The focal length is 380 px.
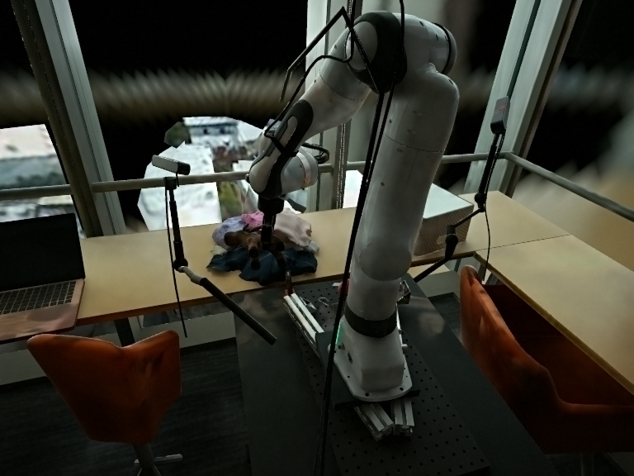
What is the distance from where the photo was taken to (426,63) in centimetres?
61.2

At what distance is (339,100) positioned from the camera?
74.1 centimetres

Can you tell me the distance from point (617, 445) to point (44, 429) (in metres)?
2.102

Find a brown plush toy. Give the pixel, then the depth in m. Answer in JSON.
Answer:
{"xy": [243, 235], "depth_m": 1.163}

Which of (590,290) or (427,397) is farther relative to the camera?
(590,290)

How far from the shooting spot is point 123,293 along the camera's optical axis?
1.178 meters

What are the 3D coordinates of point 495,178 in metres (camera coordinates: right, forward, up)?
(1.008, 2.140, 0.333)

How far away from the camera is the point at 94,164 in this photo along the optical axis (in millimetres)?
1494

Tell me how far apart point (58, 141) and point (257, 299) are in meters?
0.859

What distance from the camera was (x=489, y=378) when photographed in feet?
3.958

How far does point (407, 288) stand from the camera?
3.700 ft

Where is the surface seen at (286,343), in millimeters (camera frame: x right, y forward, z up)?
(-84, 1027, -285)

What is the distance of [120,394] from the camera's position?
1.001m

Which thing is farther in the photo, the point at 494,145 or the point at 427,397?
the point at 494,145

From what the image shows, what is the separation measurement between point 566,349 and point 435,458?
1.017m

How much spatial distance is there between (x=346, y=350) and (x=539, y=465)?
0.456m

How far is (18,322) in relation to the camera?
3.409 ft
